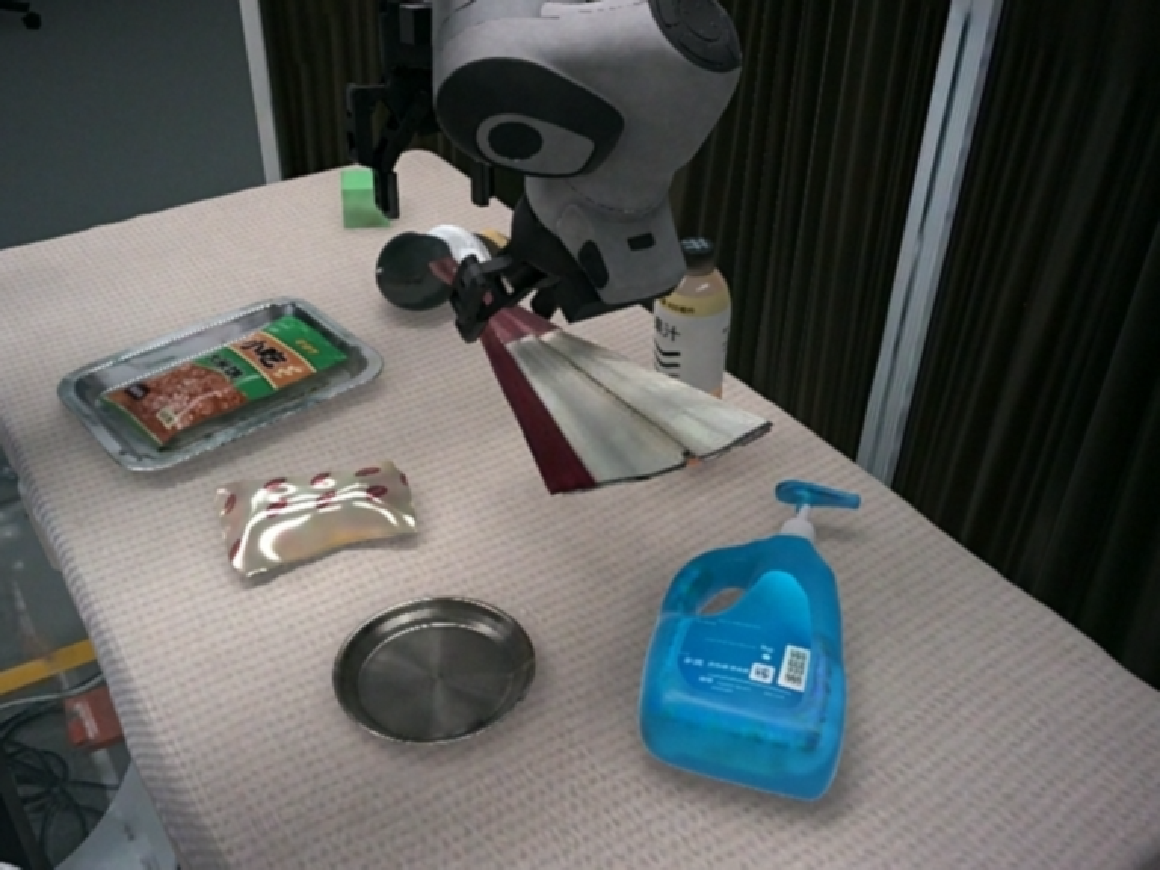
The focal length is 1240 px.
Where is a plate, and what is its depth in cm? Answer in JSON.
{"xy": [464, 683], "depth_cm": 88.7}
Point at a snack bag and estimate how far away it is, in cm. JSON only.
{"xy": [246, 366], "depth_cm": 115.5}
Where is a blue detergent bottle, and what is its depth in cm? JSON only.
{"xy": [719, 691], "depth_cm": 80.4}
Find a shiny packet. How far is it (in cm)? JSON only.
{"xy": [322, 509], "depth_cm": 98.5}
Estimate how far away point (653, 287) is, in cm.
82.8
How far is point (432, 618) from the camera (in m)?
0.935
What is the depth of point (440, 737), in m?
0.847
